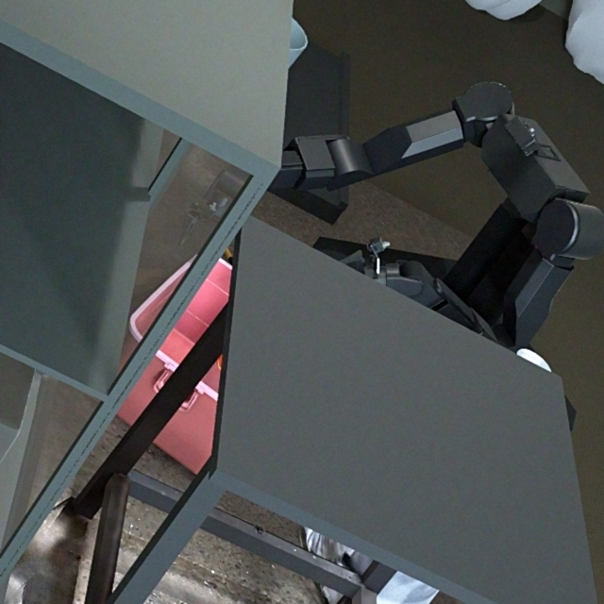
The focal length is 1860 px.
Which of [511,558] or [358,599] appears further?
[358,599]

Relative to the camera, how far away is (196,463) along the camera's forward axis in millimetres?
3957

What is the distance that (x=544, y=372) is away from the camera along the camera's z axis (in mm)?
3480

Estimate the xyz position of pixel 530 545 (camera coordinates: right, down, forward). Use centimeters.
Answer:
(36.9, 39.2, 299.9)

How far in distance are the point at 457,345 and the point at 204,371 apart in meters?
0.472

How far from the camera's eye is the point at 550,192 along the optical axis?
13.443 ft

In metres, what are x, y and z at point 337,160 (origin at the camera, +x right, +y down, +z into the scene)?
(0.081, -0.325, 4.272)

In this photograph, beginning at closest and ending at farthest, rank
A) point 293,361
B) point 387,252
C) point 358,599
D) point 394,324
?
point 293,361 < point 394,324 < point 358,599 < point 387,252

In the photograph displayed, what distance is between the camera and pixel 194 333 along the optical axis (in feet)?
14.247

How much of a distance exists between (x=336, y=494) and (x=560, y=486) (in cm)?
54.6

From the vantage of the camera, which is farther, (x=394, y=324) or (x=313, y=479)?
(x=394, y=324)

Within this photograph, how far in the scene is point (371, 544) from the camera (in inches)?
108.88

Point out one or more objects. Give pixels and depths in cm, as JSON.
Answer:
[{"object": "dark grey table", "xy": [367, 392], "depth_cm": 308.6}]

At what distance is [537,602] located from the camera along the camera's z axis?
2883mm

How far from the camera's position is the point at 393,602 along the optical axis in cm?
380.9

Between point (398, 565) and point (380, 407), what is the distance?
36.1 centimetres

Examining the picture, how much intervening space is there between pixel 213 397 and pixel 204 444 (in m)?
0.131

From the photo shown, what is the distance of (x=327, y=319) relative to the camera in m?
3.195
